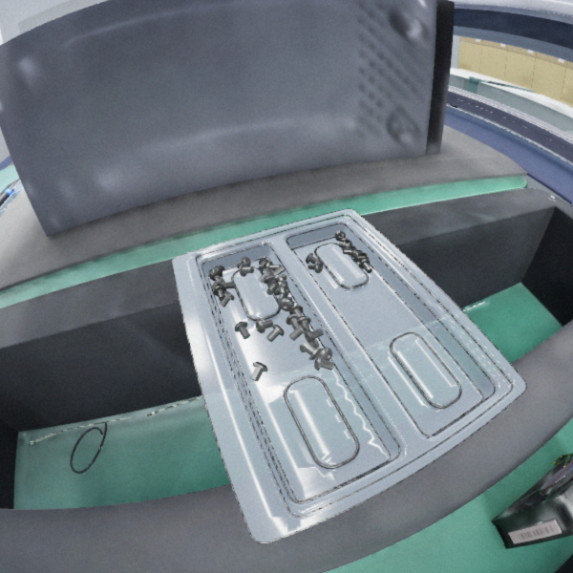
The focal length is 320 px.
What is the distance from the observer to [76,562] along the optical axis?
6.8 centimetres

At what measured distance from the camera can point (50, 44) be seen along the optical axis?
0.13 m

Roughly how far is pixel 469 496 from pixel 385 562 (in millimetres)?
106

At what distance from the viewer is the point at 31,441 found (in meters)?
0.19

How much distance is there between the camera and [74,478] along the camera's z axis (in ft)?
0.58

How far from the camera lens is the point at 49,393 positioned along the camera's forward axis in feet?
0.59

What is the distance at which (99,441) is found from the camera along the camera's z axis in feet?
0.66

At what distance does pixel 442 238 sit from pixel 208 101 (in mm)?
189

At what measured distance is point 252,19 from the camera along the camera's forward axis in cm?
16.5

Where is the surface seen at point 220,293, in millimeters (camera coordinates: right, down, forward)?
(-32, 3, 154)

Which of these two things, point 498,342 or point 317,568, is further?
point 498,342

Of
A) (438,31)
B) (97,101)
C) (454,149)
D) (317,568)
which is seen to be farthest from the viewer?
(454,149)

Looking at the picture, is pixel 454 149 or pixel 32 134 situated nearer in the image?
pixel 32 134

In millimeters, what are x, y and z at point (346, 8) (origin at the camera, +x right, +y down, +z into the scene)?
(44, -205, 172)

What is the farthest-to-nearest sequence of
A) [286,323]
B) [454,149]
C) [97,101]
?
[454,149], [97,101], [286,323]

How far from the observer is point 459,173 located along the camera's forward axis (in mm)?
263

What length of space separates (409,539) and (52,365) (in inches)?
9.83

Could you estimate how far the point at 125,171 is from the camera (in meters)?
0.21

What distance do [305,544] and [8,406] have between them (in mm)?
241

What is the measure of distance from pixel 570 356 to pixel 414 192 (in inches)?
6.99

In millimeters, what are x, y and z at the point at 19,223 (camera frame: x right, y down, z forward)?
(-275, -64, 248)

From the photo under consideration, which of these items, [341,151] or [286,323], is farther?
[341,151]

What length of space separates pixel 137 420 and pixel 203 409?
0.183 feet
